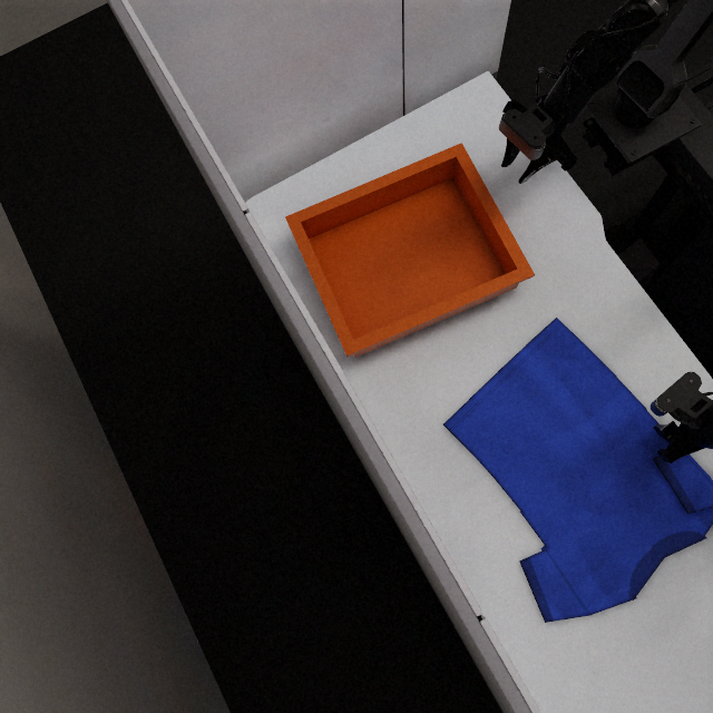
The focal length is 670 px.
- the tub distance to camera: 1.3 meters
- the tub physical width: 0.4 meters
